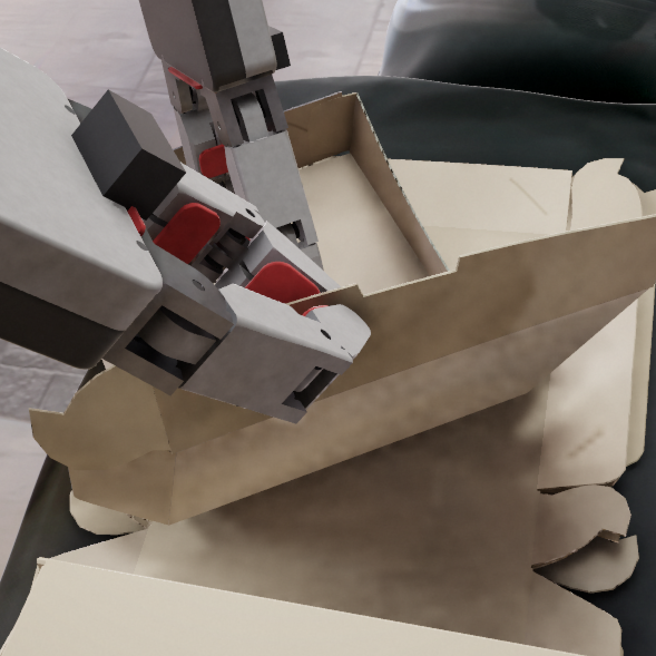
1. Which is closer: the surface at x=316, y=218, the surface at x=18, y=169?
The surface at x=18, y=169.
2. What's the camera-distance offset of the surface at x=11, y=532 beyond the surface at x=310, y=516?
Around 124.2 centimetres.
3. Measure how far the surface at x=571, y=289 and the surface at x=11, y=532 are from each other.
Around 161.5 centimetres.
